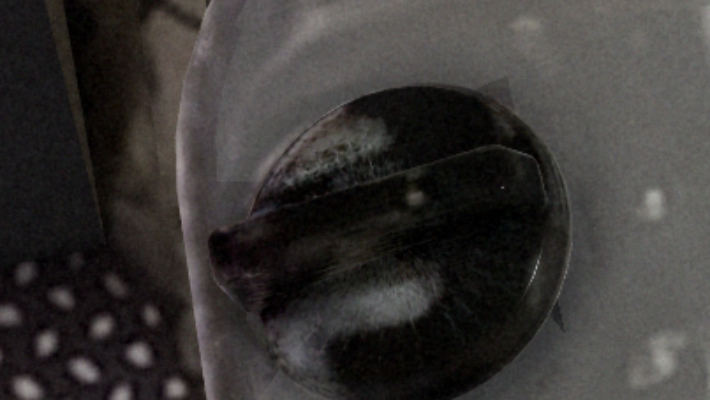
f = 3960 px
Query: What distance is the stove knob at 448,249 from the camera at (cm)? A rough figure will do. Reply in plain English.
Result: That's 51 cm.
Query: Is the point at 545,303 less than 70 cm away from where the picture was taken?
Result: yep
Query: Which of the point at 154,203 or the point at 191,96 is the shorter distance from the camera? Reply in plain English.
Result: The point at 191,96 is nearer.
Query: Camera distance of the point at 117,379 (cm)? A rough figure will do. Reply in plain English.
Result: About 148 cm.
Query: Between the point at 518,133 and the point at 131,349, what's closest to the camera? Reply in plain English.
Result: I'd say the point at 518,133.
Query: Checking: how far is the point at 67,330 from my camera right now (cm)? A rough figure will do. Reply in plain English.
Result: Maybe 149 cm.
